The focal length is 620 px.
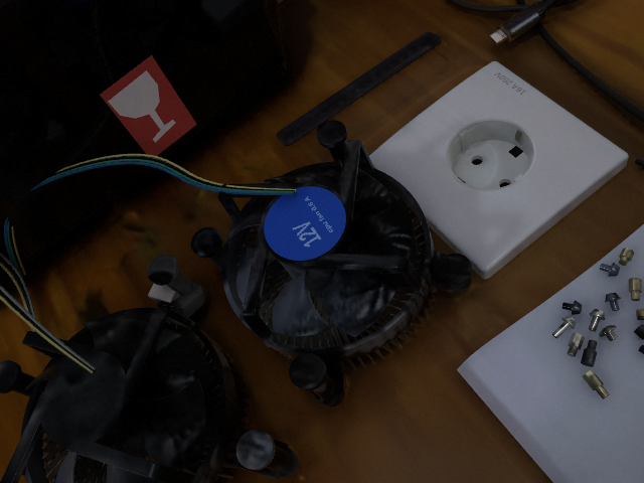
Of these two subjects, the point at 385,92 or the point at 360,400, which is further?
the point at 385,92

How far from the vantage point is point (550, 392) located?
0.241 m

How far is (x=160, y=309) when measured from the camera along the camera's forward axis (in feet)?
0.797

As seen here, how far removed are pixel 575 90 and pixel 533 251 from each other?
3.56 inches

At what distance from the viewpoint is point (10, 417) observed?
302 mm

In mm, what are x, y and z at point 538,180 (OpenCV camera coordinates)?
(96, -27, 273)

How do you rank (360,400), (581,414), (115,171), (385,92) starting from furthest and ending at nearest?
1. (385,92)
2. (115,171)
3. (360,400)
4. (581,414)

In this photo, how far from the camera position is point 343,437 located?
25.6 centimetres

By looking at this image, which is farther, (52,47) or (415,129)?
(415,129)

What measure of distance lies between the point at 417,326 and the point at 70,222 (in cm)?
18.2

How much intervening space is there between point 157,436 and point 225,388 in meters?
0.031

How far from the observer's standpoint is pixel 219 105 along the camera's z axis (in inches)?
12.69

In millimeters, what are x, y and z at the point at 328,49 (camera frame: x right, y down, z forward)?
(4, -111, 359)

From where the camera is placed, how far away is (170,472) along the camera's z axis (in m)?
0.218

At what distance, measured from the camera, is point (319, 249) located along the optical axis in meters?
0.235

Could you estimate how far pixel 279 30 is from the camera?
323 millimetres

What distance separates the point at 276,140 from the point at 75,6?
0.125 m
